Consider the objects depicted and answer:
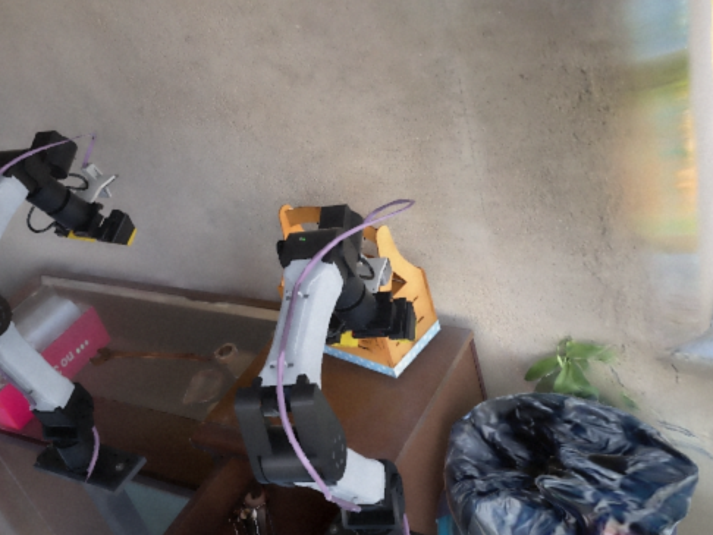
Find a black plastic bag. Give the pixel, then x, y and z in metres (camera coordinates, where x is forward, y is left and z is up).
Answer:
(608, 493), at (1.308, -0.385, -0.346)

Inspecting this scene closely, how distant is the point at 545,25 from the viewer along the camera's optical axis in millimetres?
1189

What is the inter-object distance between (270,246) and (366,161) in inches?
14.42

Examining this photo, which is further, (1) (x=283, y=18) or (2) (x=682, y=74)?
(1) (x=283, y=18)

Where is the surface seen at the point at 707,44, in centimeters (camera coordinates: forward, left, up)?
(123.4, -51.9, 32.9)

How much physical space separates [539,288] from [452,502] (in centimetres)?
39.6

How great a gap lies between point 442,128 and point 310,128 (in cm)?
26.4

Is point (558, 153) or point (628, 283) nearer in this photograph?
point (558, 153)

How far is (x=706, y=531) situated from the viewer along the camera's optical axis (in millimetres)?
1679

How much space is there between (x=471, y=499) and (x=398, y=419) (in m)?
0.179

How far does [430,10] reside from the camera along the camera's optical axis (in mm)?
1264

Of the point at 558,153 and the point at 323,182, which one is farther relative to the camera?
the point at 323,182

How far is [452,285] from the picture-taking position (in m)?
1.599

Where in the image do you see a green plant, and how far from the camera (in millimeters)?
(577, 380), 1528 millimeters

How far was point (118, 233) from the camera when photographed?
4.989ft

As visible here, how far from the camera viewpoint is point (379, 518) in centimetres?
118.7

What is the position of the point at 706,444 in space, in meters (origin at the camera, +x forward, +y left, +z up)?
(1.536, -0.633, -0.321)

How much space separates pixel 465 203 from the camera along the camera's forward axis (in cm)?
146.0

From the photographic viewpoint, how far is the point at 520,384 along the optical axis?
167.9 cm
